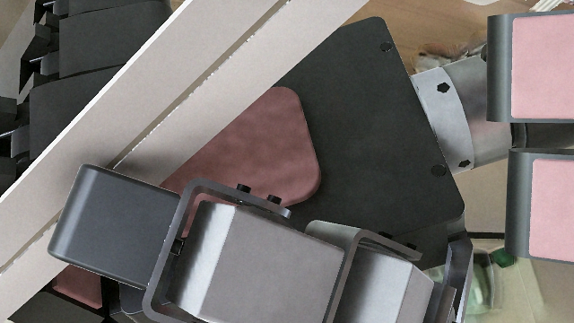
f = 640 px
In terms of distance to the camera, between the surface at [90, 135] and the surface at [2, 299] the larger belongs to the surface at [2, 299].
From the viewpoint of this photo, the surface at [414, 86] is 10.2 inches away.
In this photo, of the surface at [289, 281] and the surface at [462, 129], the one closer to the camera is the surface at [289, 281].
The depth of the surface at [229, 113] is 6.5 inches.
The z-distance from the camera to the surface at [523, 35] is 5.9 inches.
